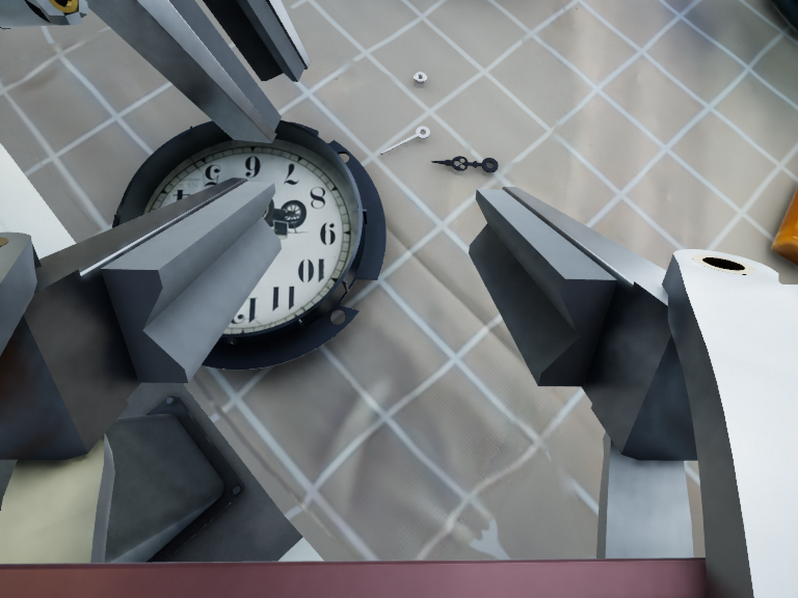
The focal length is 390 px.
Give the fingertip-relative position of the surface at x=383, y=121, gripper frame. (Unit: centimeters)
right: 0.2 cm / up: 1.9 cm / forward: 12.3 cm
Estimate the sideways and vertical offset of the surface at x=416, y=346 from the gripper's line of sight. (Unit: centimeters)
right: 1.6 cm / down: 7.5 cm
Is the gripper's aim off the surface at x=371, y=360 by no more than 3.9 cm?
no
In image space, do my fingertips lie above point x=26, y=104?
no
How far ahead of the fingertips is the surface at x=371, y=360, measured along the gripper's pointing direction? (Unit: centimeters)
around 3.5 cm
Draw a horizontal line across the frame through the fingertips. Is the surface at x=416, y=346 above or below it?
below
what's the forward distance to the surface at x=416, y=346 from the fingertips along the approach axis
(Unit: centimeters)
around 4.0 cm
